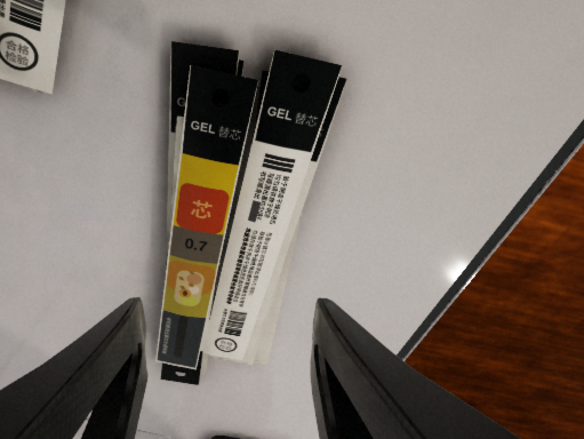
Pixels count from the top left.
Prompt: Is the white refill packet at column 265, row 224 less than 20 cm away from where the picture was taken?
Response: yes

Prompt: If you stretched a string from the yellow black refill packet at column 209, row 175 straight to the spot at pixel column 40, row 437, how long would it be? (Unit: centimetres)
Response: 11.1

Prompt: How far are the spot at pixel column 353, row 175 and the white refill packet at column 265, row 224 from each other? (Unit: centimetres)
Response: 4.7

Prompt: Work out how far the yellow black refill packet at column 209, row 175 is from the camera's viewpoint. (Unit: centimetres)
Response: 14.2

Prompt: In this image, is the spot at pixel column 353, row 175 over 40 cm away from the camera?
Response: no

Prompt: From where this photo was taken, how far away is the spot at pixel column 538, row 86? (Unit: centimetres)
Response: 15.2

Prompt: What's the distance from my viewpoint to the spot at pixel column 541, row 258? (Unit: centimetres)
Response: 165.8

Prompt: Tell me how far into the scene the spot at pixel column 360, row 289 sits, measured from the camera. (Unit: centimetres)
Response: 20.4

